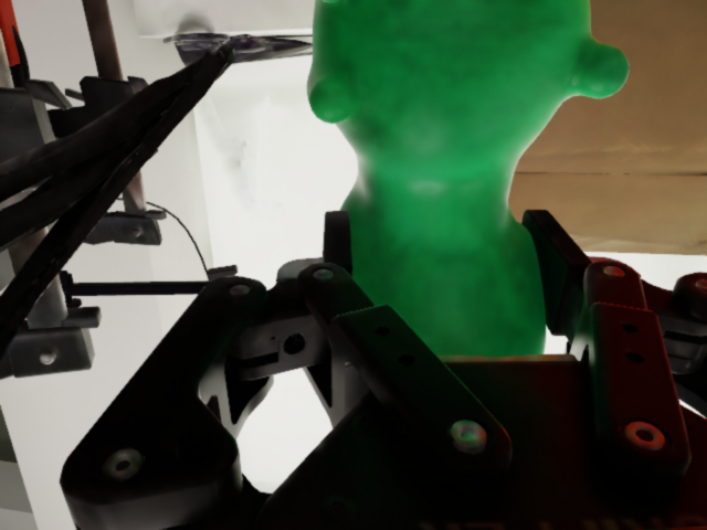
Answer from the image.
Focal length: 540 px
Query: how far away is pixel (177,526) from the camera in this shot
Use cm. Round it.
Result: Around 8 cm.
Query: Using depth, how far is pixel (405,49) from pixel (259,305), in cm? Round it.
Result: About 6 cm apart.
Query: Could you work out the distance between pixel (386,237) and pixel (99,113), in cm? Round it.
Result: I'd say 33 cm.
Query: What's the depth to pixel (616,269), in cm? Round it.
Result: That's 13 cm.
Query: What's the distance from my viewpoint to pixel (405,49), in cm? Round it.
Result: It's 10 cm away.
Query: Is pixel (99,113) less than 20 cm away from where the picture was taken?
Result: No.
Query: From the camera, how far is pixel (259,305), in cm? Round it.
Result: Looks like 11 cm.
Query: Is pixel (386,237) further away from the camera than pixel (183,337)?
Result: Yes.
